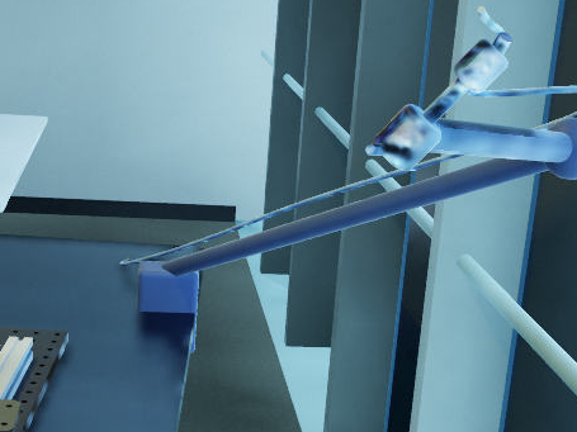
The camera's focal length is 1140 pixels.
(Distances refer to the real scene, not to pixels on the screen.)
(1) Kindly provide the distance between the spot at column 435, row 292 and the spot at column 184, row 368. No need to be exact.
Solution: approx. 3ft
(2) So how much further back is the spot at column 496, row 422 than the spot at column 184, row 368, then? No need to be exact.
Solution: approx. 3ft
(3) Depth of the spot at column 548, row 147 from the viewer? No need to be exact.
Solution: approx. 3ft
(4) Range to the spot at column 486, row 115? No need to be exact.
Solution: approx. 7ft
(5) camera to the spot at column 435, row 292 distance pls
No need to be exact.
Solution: approx. 7ft
